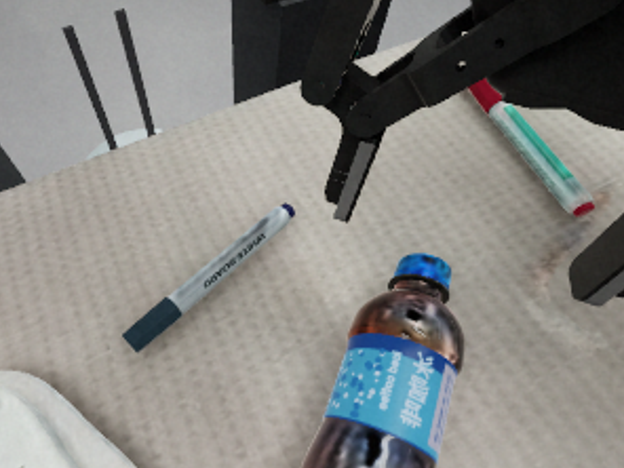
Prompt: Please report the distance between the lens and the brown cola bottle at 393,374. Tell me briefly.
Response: The brown cola bottle at 393,374 sits about 185 mm away.

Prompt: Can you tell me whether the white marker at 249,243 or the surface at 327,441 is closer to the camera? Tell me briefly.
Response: Looks like the surface at 327,441.

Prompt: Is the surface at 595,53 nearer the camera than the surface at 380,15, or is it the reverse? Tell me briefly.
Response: The surface at 595,53 is closest.

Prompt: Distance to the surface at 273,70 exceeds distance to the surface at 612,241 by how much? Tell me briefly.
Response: The surface at 273,70 is farther by 339 mm.

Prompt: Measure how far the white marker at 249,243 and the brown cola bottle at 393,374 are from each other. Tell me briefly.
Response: Estimated: 119 mm.

